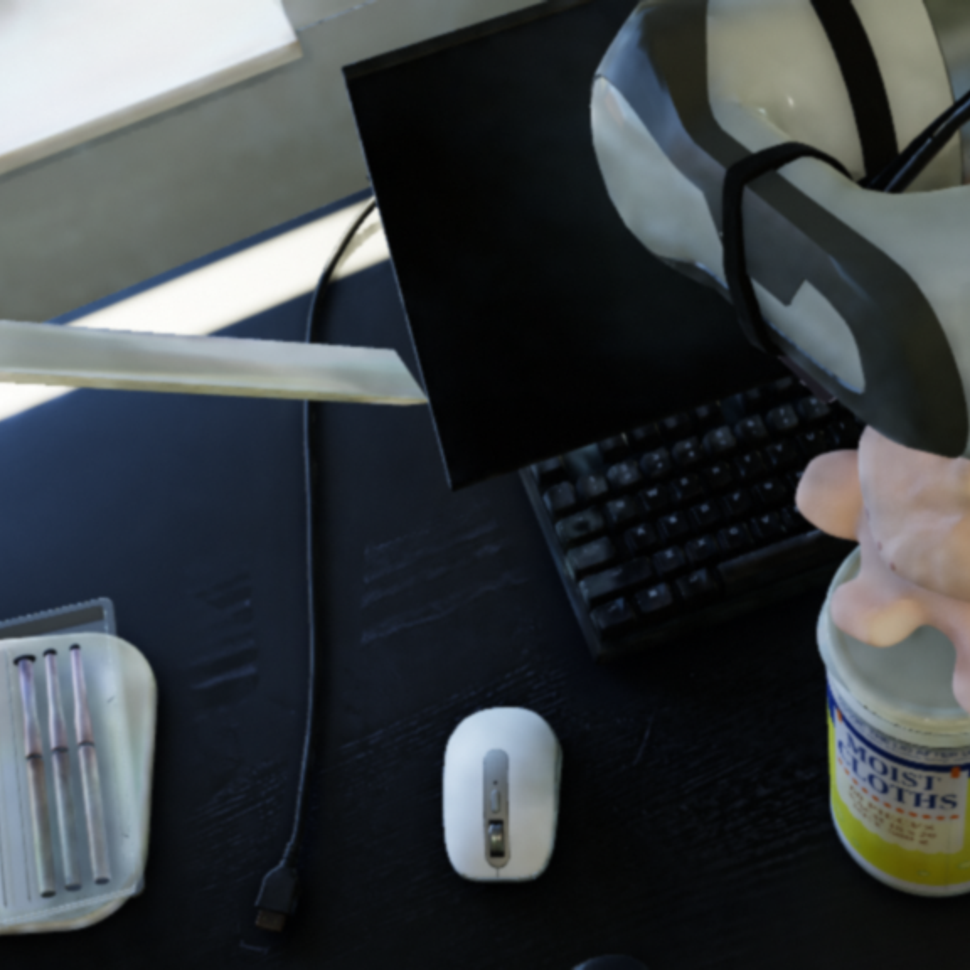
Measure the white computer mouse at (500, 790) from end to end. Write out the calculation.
True size ≈ 9.4 cm
Opposite edges: (494, 880), (507, 707)
Apparent size = √((507 − 494)² + (880 − 707)²) = 173 px
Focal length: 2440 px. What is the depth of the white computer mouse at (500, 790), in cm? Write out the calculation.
Depth = focal length × true size ÷ apparent size = 2440 × 9.4 ÷ 173 = 132.6 cm
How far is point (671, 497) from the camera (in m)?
1.359
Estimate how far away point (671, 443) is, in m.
1.374
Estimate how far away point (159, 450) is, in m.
1.449
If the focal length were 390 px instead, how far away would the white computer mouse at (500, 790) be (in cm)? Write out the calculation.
Depth = focal length × true size ÷ apparent size = 390 × 9.4 ÷ 173 = 21.2 cm
